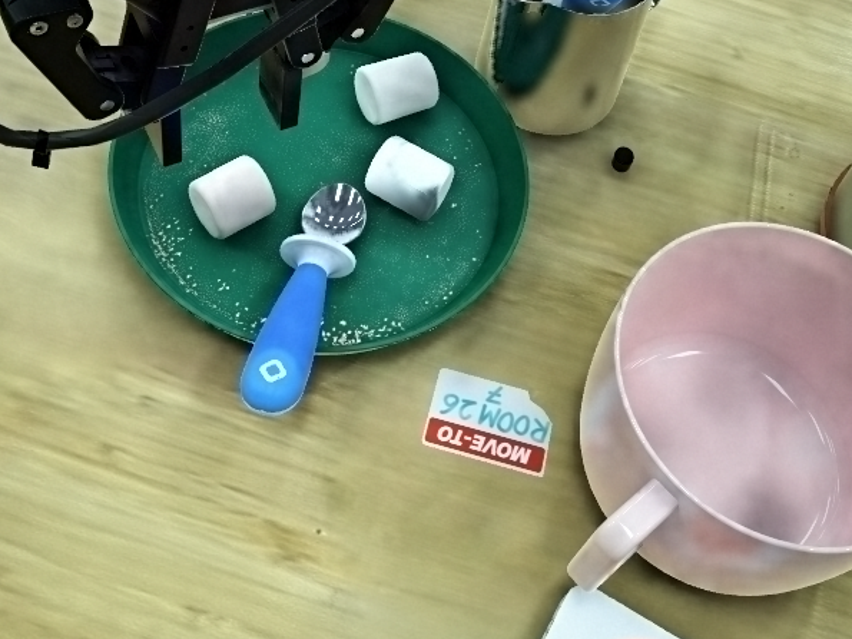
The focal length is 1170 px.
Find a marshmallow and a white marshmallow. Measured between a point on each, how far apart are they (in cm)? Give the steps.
Marshmallow: at (378, 88), depth ≈ 53.1 cm
White marshmallow: at (405, 164), depth ≈ 50.8 cm
Offset across the image ≈ 3.8 cm
Depth offset = 53.1 − 50.8 = 2.3 cm
Total distance = √(offset across the image² + depth offset²) = √(3.8² + 2.3²) = 4.4 cm
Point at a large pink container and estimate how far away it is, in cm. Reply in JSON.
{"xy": [846, 421], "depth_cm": 47.7}
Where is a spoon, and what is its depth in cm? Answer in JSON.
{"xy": [265, 386], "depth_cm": 43.0}
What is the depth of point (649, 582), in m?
0.45
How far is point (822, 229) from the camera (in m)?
0.54
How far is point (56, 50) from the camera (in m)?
0.34
